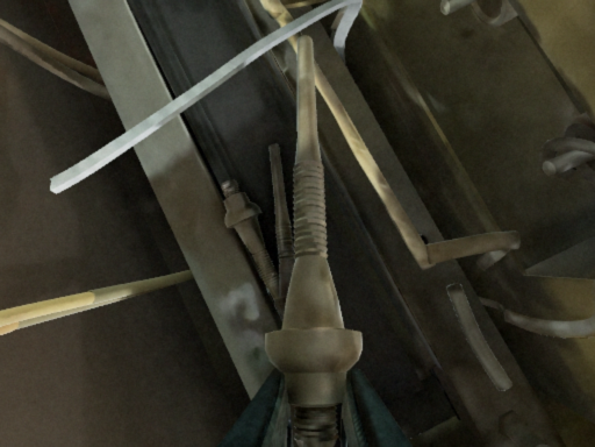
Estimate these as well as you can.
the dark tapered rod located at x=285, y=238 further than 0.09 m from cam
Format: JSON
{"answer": true}
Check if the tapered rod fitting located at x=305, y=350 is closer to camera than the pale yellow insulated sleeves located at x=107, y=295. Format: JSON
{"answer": true}
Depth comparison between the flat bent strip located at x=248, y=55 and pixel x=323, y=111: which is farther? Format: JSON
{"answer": "pixel x=323, y=111"}
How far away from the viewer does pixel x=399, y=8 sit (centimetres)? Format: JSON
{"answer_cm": 25.4}
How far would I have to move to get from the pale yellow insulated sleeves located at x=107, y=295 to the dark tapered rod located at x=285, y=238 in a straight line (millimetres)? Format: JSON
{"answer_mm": 103}
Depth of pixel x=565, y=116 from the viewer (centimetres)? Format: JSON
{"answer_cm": 23.2}
